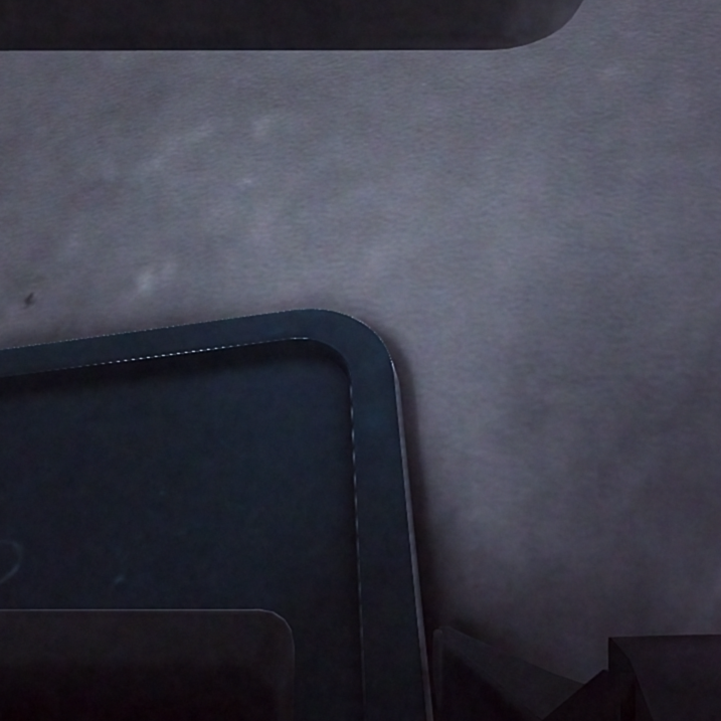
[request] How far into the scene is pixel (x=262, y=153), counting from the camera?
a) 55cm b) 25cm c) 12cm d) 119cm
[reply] b) 25cm
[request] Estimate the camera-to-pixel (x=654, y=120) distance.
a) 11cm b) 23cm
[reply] b) 23cm
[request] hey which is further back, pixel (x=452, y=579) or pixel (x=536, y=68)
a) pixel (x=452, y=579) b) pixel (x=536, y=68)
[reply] b) pixel (x=536, y=68)
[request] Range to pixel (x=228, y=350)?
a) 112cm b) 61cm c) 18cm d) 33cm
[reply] c) 18cm
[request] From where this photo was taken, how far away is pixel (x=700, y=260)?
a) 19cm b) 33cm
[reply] a) 19cm
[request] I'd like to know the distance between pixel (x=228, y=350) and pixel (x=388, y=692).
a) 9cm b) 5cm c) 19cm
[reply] a) 9cm
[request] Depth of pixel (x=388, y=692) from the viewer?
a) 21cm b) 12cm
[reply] b) 12cm
